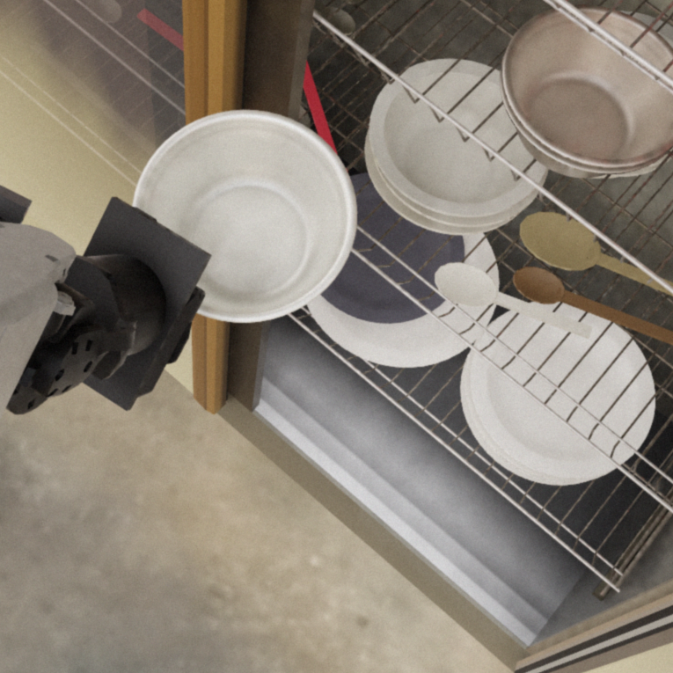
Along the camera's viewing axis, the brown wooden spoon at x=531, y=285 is 111.9 centimeters out.
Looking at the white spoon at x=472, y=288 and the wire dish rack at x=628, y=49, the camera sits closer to the wire dish rack.
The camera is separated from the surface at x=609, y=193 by 136.9 centimeters.
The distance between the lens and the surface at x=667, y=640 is 105.2 centimeters.
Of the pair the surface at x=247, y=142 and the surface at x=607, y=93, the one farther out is the surface at x=607, y=93.
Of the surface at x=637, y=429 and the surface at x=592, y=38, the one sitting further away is the surface at x=637, y=429.
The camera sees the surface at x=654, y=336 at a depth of 110.7 centimeters.
